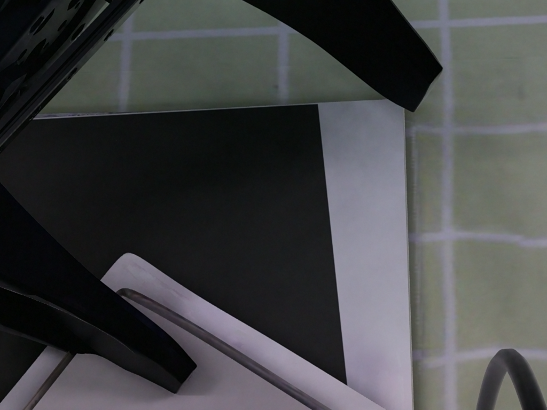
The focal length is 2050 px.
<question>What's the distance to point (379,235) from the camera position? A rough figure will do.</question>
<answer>Approximately 22 inches.</answer>
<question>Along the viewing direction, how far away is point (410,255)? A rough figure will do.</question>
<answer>Approximately 22 inches.</answer>
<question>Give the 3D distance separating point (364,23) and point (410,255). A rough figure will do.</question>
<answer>Approximately 3 inches.</answer>
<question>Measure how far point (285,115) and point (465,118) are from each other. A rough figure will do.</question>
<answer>Approximately 2 inches.</answer>
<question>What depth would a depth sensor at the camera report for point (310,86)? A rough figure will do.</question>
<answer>Approximately 24 inches.</answer>
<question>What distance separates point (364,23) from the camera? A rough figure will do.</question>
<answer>Approximately 21 inches.</answer>
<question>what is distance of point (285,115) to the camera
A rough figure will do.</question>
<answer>Approximately 23 inches.</answer>
